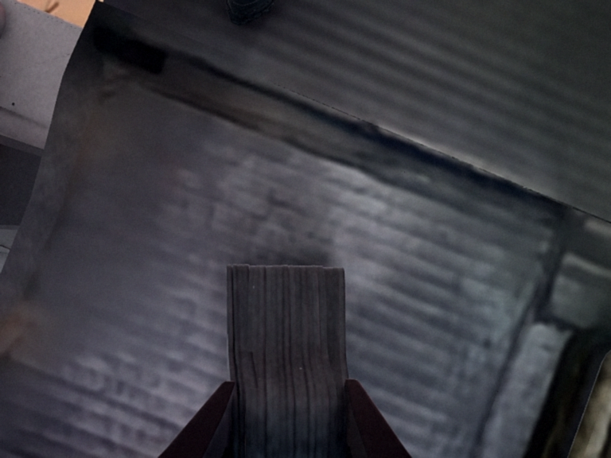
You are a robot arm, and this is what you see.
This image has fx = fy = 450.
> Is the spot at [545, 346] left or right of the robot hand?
Right
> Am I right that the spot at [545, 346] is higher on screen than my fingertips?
Yes
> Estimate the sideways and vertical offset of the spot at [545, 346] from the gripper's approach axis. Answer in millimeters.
Right 97 millimeters, down 30 millimeters
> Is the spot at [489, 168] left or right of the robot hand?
Right
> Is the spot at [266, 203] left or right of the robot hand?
Left
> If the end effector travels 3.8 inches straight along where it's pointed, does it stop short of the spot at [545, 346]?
No
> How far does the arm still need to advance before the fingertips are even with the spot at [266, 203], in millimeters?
79 millimeters
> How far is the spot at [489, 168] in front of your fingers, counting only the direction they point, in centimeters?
8.5 centimeters
